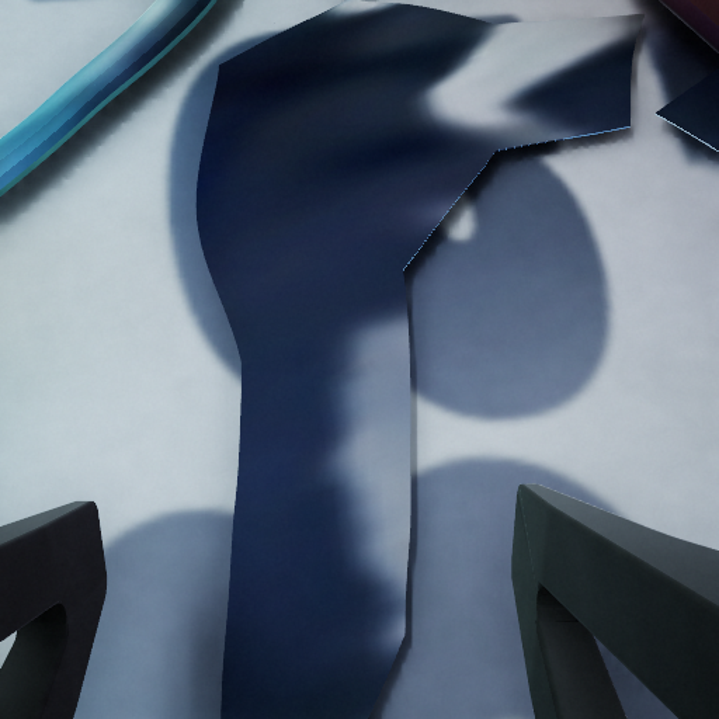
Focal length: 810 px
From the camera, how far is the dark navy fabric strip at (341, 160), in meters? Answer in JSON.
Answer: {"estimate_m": 0.157}
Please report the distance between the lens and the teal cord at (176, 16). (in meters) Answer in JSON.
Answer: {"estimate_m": 0.169}
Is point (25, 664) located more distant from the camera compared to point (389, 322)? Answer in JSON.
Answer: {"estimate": false}
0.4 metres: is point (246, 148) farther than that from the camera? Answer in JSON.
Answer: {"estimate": false}
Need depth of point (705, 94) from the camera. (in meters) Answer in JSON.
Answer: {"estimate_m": 0.166}
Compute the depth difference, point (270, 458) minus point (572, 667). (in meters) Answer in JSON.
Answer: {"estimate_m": 0.047}
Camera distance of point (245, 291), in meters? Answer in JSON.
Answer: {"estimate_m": 0.148}
